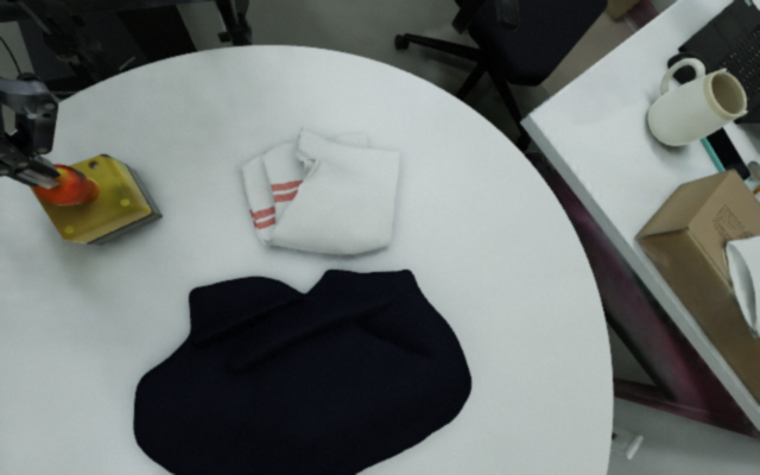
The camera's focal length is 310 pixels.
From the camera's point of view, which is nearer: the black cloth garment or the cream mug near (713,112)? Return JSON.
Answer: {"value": "black cloth garment"}
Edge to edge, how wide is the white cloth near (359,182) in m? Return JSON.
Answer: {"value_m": 0.199}
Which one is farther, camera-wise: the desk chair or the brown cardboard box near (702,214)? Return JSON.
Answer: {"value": "desk chair"}
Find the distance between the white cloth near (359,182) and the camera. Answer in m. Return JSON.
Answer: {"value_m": 0.401}
